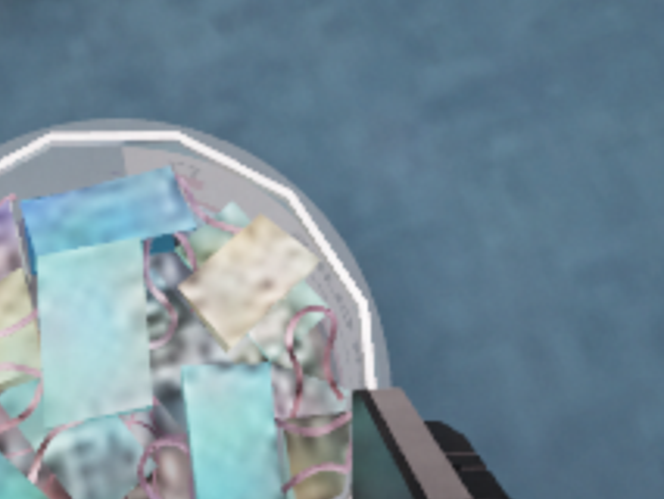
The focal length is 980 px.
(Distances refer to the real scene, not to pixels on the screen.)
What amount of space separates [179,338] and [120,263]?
0.98 inches

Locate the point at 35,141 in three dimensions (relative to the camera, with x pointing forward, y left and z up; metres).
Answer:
(0.181, 0.056, 0.020)

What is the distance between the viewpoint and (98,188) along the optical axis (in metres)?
0.186

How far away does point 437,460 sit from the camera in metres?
0.129

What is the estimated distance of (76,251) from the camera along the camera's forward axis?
18.1 centimetres

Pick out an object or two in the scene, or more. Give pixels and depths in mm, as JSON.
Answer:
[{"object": "light turquoise block", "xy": [222, 441], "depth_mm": 176}]

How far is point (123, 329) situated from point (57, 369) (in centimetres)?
1.4

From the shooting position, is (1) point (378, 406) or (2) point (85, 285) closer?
(1) point (378, 406)

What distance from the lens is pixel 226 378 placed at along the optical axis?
0.586 ft

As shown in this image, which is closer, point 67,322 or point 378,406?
point 378,406

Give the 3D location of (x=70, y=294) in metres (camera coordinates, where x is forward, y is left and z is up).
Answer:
(0.179, 0.048, -0.009)

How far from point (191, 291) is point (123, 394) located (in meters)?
0.022

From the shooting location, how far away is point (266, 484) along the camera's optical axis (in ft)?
0.577

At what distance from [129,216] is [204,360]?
0.034m

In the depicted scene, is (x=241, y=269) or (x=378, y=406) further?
(x=241, y=269)

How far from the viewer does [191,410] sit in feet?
0.579

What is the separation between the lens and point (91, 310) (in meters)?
0.179

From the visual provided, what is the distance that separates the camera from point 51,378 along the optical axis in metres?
0.175
